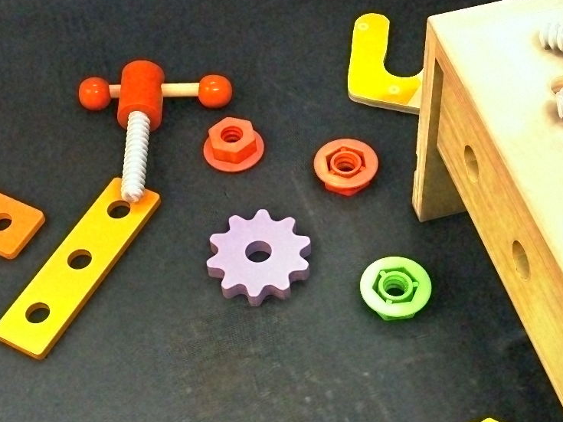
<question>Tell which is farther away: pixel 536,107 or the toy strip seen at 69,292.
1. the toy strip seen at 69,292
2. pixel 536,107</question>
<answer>1. the toy strip seen at 69,292</answer>
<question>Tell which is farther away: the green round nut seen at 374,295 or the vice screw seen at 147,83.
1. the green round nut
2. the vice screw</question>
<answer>2. the vice screw</answer>
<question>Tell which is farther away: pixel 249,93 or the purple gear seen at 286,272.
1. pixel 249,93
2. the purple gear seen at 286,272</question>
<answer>1. pixel 249,93</answer>
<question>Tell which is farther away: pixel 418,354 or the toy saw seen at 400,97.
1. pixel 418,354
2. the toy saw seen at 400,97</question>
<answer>2. the toy saw seen at 400,97</answer>
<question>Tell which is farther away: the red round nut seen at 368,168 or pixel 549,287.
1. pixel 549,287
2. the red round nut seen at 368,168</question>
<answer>2. the red round nut seen at 368,168</answer>
